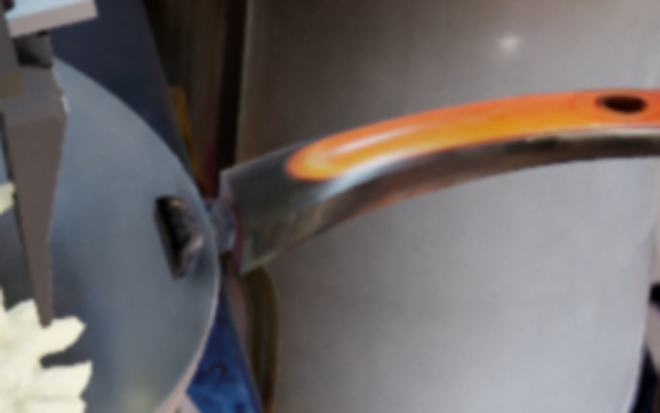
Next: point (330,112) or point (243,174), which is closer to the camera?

Point (243,174).

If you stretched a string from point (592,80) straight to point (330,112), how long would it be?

18 centimeters.

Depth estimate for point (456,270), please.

252 centimeters.

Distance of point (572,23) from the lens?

241 centimeters.

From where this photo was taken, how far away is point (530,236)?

251 centimeters.

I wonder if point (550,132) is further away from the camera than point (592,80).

No.

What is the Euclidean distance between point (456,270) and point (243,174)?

118 centimeters.

